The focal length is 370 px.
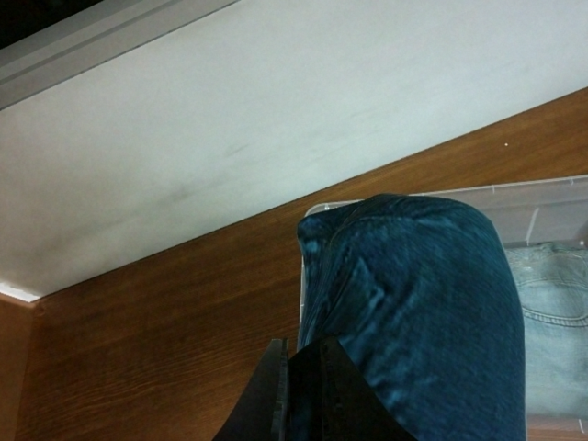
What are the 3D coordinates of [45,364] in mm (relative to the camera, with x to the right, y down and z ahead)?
(-445, 257, 655)

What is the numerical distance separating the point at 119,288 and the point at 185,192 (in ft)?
0.830

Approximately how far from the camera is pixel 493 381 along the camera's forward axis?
0.090 m

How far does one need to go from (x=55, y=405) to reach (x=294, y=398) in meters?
0.709

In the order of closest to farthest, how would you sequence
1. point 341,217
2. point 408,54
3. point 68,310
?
point 341,217
point 408,54
point 68,310

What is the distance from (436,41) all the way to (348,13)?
0.137 m

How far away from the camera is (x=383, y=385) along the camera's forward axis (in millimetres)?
90

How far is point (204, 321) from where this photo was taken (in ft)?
1.997

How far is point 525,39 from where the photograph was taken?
505 millimetres

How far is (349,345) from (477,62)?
55.2cm

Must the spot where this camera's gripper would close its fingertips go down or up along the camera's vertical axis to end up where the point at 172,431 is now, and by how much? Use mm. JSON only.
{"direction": "down", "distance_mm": 274}

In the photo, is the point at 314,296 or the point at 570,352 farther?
the point at 570,352

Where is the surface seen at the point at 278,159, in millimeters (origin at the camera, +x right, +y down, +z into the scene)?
(-24, -97, 579)

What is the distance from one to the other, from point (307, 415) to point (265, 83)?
435mm

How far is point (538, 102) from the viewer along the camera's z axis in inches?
24.53

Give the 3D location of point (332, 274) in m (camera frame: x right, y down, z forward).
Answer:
(0.012, 0.017, 0.119)

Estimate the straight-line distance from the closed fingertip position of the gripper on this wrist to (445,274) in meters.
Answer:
0.044

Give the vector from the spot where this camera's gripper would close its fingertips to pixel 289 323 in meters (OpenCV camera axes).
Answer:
(-0.009, 0.124, 0.469)

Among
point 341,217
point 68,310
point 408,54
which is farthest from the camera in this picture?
point 68,310

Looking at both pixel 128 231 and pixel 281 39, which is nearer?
pixel 281 39

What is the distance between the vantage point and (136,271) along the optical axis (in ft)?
2.293

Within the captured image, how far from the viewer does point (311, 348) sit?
96 millimetres

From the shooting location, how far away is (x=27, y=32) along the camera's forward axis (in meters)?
0.396

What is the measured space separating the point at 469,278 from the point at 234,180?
0.523 m

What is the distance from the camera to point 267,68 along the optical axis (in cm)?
44.4

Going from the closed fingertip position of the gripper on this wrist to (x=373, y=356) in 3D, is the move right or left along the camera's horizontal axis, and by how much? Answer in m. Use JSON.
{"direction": "right", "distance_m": 0.018}

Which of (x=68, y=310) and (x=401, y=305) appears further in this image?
(x=68, y=310)
